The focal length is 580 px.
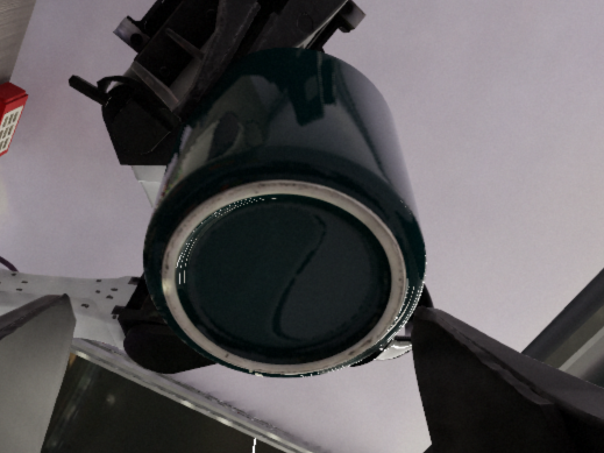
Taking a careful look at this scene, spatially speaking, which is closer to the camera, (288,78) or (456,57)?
(288,78)

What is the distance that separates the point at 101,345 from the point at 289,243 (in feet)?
3.257

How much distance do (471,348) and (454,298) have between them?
908mm

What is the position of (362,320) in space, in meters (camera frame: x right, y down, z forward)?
(0.018, 0.028, 0.175)

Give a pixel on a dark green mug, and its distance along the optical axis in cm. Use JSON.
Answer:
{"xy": [275, 234], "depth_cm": 16.0}

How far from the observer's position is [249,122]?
161 millimetres

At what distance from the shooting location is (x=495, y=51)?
0.808m

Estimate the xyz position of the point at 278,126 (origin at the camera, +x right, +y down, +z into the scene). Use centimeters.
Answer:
(-0.6, -2.7, 15.7)

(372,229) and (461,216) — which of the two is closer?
(372,229)

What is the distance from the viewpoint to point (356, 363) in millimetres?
185

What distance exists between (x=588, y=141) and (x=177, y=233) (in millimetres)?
847

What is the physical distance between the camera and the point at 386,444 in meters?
1.139

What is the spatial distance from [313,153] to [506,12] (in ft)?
2.431

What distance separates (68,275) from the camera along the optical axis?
1.001 meters

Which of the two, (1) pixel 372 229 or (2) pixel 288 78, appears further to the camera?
(2) pixel 288 78

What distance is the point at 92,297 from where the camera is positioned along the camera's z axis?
22.56 inches

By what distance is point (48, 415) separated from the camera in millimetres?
130

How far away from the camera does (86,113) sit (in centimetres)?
86.7
